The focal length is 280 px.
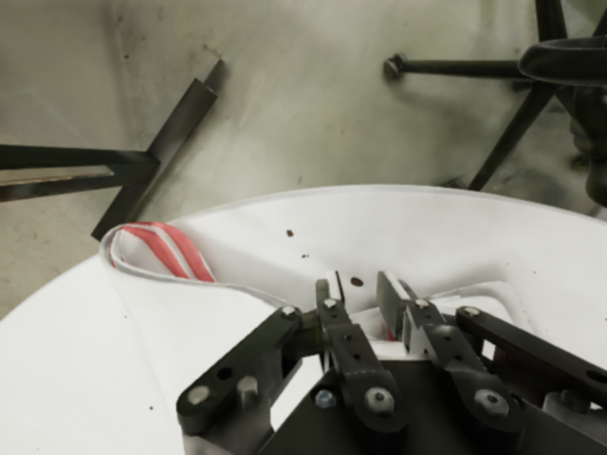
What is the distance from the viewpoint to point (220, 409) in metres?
0.074

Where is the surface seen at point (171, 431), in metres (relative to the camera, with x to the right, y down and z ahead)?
(-0.111, 0.171, 0.231)

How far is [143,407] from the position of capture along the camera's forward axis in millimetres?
226

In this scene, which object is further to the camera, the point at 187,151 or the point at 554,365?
the point at 187,151

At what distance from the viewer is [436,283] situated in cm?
19.1

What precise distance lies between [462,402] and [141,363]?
231 mm

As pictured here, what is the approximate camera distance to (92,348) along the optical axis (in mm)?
213

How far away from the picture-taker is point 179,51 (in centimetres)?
82.8

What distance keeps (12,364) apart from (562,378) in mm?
344

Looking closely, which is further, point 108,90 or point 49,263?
point 49,263

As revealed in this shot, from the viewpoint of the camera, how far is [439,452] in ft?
0.201

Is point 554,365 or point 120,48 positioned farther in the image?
point 120,48

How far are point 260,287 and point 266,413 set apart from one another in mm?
122

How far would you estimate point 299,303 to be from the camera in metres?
0.198

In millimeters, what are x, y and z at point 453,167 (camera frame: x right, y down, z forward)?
(481, -193, 882)

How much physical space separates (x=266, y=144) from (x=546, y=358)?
2.871 ft

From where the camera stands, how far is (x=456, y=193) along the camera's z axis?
176 millimetres
